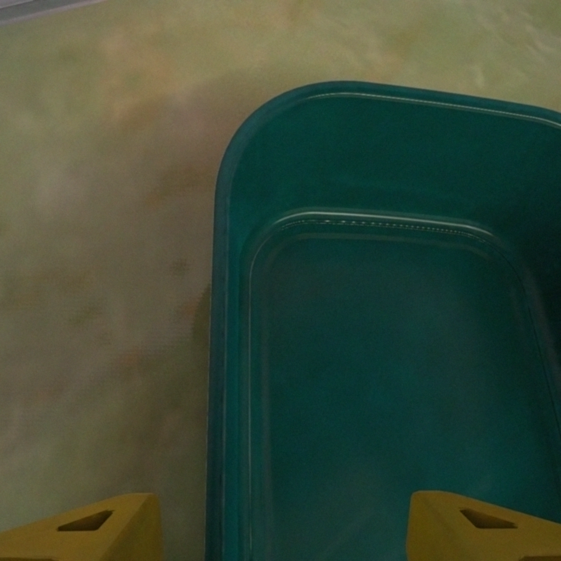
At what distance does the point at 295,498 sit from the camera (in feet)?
0.55

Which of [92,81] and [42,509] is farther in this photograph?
[92,81]

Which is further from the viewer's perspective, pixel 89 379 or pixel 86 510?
pixel 89 379

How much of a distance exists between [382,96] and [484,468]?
0.14 metres

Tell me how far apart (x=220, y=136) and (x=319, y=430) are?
0.14m

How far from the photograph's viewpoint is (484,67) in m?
0.28

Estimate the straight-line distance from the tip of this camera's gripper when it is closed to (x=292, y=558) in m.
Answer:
0.10

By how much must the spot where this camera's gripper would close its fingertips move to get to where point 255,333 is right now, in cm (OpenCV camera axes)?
(-1.1, -1.9, 10.7)

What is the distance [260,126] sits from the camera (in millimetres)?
151

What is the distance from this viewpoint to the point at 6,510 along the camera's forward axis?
0.15 metres

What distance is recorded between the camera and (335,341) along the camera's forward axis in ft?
0.64

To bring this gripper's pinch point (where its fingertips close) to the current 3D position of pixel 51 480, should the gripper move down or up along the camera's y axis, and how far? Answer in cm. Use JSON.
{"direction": "down", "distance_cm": 2.6}

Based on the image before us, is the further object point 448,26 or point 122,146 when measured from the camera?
point 448,26

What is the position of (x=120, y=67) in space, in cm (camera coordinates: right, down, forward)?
(-7.5, -10.0, 22.8)

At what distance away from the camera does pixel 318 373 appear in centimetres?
18.7

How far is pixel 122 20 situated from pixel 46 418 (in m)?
0.19

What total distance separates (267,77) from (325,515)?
20.0 cm

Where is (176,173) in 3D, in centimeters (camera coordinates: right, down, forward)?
(-4.5, -4.7, 21.3)

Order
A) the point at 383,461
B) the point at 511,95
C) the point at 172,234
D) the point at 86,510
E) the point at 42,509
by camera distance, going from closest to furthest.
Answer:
the point at 86,510 → the point at 42,509 → the point at 383,461 → the point at 172,234 → the point at 511,95

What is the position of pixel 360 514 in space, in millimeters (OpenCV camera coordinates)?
(28, 82, 171)

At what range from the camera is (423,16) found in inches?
11.38

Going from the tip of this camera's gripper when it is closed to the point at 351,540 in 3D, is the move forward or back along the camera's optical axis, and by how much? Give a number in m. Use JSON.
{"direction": "forward", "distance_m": 0.087}

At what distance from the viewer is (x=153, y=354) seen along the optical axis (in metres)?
0.18

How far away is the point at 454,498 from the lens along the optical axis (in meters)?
0.07

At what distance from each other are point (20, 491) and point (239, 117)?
0.18m

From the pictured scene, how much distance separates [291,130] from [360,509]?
134 mm

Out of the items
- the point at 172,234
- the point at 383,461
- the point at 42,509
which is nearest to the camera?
the point at 42,509
